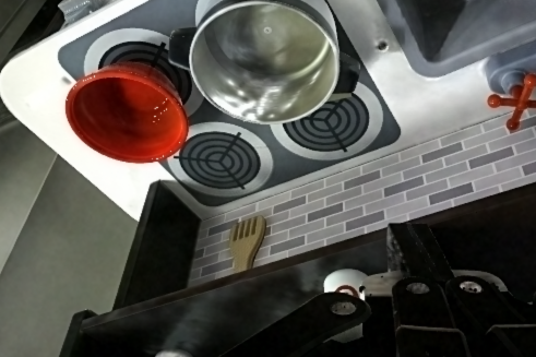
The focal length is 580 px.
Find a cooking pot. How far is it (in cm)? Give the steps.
Position in the image: (239, 56)
Edges: (213, 105), (326, 3)
Size in the image = sqrt((326 - 213)**2 + (105 - 3)**2) = 152 px
Actual size ~ 13.2 cm
Distance = focal length * actual size / size in the image = 580 * 13.2 / 152 = 50.4 cm
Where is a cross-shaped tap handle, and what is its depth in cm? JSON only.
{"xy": [523, 94], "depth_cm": 49.4}
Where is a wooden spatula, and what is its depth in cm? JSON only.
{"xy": [246, 253], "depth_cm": 62.3}
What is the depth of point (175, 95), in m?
0.53
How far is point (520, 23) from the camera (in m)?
0.52
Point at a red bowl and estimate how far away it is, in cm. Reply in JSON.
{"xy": [112, 100], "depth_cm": 57.4}
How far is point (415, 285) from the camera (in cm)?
12.5
